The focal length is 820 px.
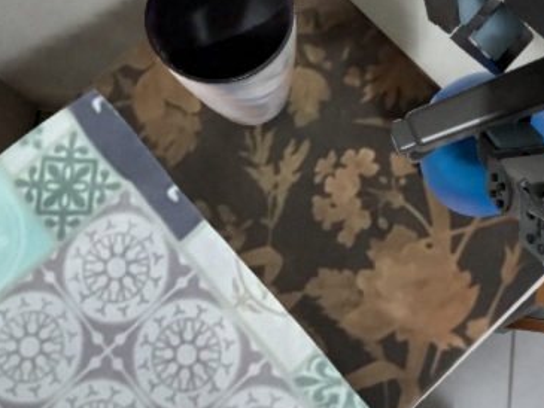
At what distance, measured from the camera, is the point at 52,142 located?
63.0 centimetres

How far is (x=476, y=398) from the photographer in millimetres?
1369

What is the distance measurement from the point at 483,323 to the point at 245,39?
0.267 m

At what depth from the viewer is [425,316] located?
56.5cm

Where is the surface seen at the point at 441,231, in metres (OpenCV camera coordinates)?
(0.122, 0.020, 0.577)

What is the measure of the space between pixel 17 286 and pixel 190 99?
0.181 m

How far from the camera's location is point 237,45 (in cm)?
60.6

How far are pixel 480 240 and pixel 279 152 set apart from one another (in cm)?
16.0

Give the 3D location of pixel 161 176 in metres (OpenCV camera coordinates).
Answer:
(-0.079, -0.021, 0.613)

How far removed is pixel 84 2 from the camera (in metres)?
0.987

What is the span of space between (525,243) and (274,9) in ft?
0.976

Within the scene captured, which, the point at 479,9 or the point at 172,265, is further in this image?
the point at 172,265

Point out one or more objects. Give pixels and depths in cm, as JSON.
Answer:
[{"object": "white cup", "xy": [224, 32], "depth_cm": 58.9}]

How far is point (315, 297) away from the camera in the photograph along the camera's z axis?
1.899ft

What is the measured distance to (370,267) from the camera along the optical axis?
57.8 cm

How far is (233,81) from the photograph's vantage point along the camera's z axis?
19.07 inches
